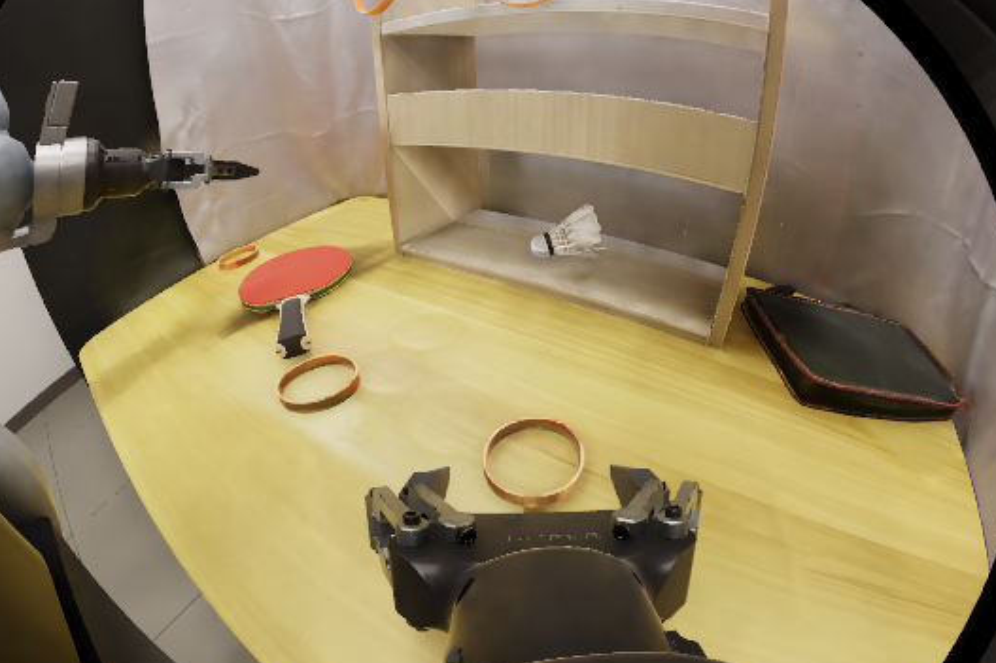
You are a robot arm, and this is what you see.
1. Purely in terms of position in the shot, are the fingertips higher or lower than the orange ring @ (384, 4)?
In the shot, the fingertips appear lower than the orange ring @ (384, 4).
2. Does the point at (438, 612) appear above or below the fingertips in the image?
In the image, the point at (438, 612) is below the fingertips.
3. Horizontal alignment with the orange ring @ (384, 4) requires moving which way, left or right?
left
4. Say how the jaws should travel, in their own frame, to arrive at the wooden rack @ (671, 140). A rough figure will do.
You'd move 5 inches to the right, 9 inches up and 3 inches forward.
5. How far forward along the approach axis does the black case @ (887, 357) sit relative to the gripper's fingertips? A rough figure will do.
4 inches ahead.
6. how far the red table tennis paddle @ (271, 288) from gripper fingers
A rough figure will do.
approx 15 inches
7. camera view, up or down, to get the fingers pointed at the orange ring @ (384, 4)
Move the hand up.
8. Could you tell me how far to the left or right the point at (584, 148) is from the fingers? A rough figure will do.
My estimate is 2 inches to the right.
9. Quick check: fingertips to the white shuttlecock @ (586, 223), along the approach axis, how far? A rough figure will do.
It's 9 inches.
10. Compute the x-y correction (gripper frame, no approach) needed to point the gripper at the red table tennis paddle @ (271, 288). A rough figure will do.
The sideways and vertical offset from the gripper's axis to the red table tennis paddle @ (271, 288) is 11 inches to the left and 5 inches up.
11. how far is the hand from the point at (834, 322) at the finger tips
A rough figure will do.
The fingertips are 15 inches from the point at (834, 322).
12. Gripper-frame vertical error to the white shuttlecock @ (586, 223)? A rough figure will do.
For the arm to point straight at the white shuttlecock @ (586, 223), its up/down shift in the gripper's own frame is 8 inches up.
